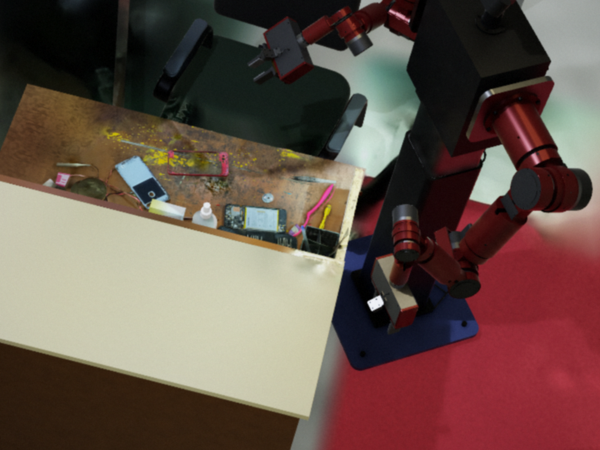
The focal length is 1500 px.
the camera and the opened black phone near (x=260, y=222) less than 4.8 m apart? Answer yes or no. Yes
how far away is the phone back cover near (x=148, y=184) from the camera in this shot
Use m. 3.78
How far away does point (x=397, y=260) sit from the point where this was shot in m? 3.32
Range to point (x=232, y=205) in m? 3.78
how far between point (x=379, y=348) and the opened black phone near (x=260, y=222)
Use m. 0.84
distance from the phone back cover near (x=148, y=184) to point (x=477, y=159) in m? 0.85
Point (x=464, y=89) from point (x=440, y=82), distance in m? 0.13
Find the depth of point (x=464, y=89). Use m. 3.50
